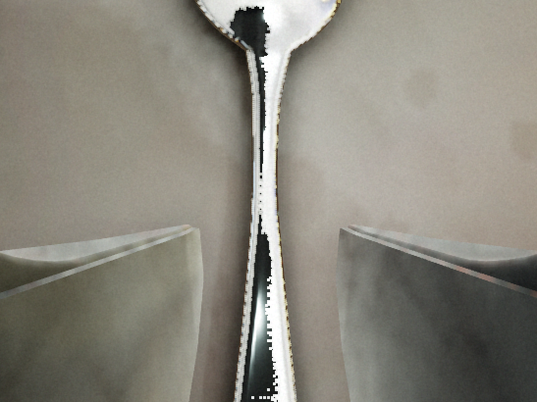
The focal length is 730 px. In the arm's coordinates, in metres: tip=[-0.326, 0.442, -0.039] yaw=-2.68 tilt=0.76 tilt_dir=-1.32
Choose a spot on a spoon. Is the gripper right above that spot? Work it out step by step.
Spoon: at (273, 0)
Going straight down, the gripper lands at: (233, 236)
Error right in the picture: about 0.005 m
Error up in the picture: about 0.047 m
Picture right, in the arm's axes = (cos(yaw), sin(yaw)) = (cos(-2.68), sin(-2.68)) = (-0.895, -0.445)
Picture up, in the arm's axes = (-sin(yaw), cos(yaw)) = (0.445, -0.895)
Move = error right * picture right + error up * picture up = 0.005 * (-0.895, -0.445) + 0.047 * (0.445, -0.895) = (0.016, -0.044) m
New position = tip + move = (-0.326, 0.442) + (0.016, -0.044) = (-0.310, 0.398) m
Length of the move = sqrt(0.016^2 + (-0.044)^2) = 0.047 m
Lined up (within 0.02 m)? 0.047 >= 0.02, so no
